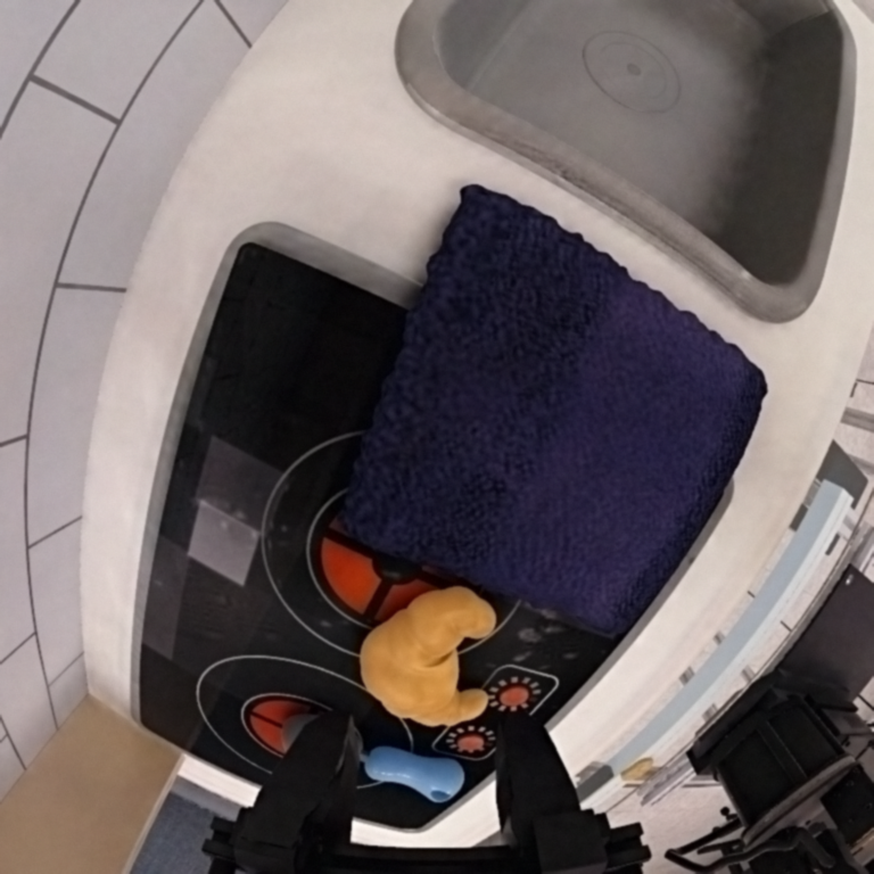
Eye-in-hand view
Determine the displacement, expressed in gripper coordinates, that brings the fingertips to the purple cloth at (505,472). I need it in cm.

right by 2.2 cm / up by 6.9 cm / forward by 3.1 cm

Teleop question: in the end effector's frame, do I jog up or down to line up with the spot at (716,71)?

up

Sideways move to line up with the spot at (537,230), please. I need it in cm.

right by 3.0 cm

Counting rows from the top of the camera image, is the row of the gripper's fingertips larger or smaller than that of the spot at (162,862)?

smaller

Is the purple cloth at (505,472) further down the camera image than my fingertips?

no

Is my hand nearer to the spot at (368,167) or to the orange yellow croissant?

the orange yellow croissant

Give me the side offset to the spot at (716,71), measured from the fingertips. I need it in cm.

right by 16.3 cm

